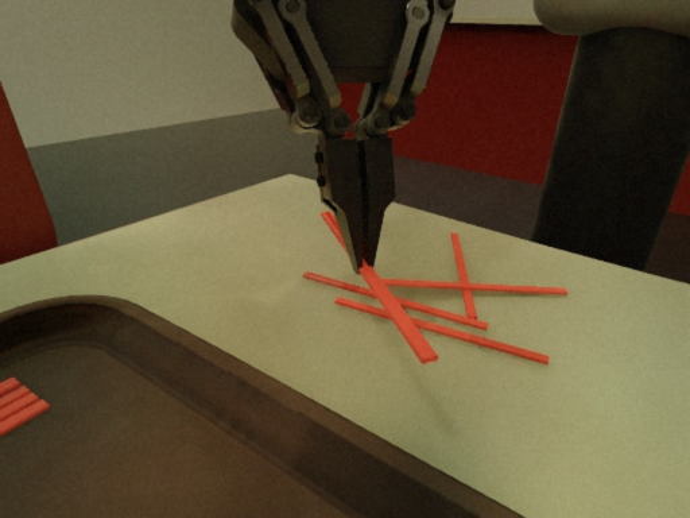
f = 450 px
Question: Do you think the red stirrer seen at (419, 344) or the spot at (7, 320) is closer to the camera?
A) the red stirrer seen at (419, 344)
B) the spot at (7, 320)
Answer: A

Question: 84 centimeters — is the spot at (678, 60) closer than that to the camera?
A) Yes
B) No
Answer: A

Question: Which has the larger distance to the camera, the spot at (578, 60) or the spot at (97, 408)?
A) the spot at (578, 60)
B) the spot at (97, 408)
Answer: A

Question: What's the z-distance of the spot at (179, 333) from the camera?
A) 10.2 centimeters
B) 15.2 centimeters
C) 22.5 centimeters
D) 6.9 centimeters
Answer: C

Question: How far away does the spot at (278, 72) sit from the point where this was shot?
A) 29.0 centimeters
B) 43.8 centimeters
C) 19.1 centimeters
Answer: C

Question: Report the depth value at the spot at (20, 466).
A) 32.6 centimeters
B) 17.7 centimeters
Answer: B

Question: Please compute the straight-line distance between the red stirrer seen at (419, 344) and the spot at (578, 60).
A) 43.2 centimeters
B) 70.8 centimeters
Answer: A

